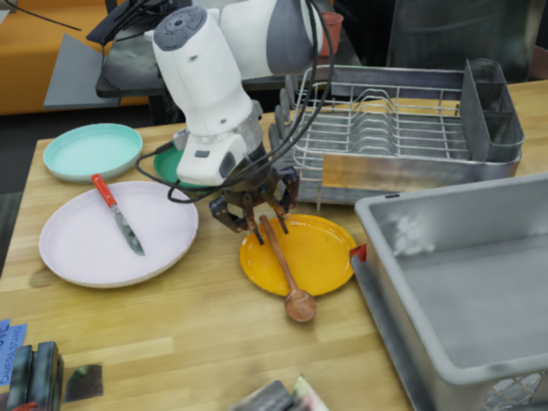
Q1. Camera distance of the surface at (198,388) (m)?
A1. 0.648 m

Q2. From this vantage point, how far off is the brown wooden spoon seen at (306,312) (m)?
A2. 0.713 m

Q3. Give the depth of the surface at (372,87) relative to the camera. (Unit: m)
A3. 1.087 m

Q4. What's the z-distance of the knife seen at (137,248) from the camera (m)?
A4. 0.834 m

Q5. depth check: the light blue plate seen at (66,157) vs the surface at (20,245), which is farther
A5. The light blue plate seen at (66,157)

